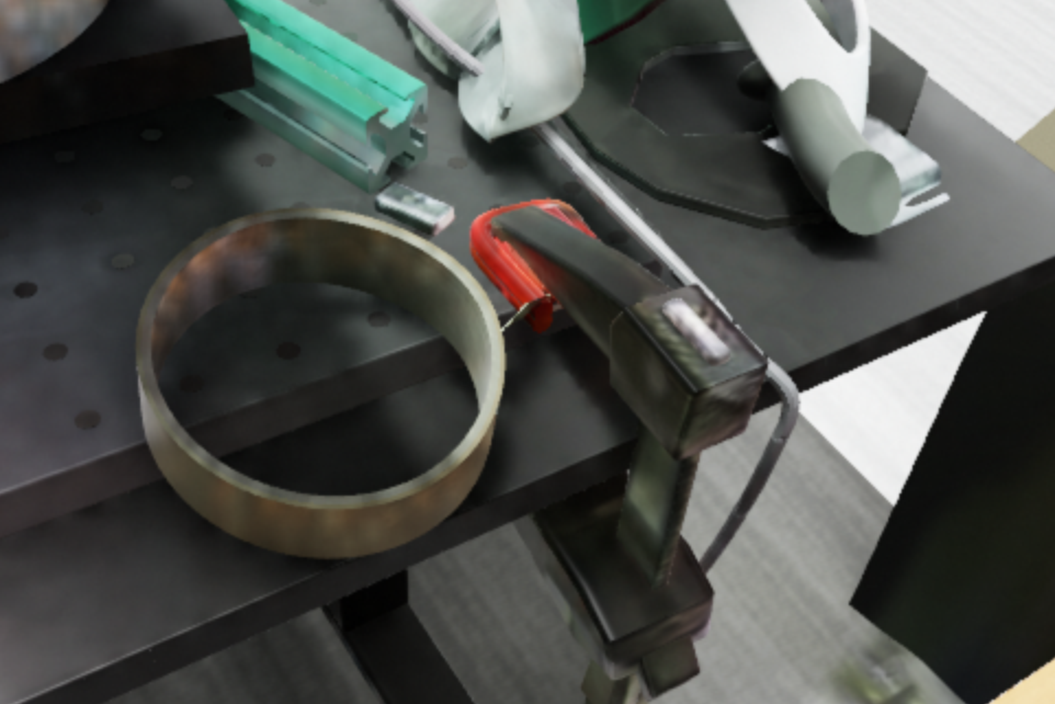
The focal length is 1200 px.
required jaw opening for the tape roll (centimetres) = 8.5
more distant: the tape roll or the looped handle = looped handle
